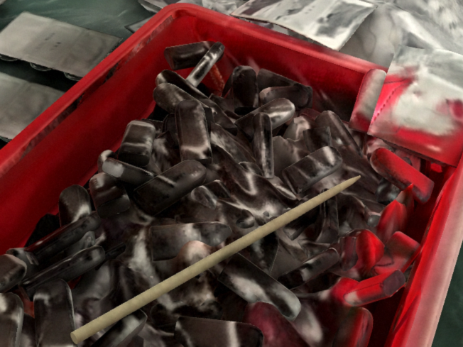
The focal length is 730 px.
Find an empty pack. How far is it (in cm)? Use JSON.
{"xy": [437, 128], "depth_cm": 46.7}
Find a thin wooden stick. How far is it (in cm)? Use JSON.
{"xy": [150, 294], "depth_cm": 34.7}
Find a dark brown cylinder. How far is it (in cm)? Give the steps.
Position in the image: (189, 135)
Edge pixels: (177, 134), (207, 130)
Size in pixels = √((207 − 177)² + (134 − 130)²) = 30 px
True size ≈ 1.8 cm
Distance = focal length × true size ÷ size in pixels = 730 × 1.8 ÷ 30 = 43.8 cm
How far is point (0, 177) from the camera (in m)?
0.391
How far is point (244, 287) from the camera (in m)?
0.364
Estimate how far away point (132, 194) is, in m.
0.403
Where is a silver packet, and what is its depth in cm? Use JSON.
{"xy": [70, 48], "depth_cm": 56.2}
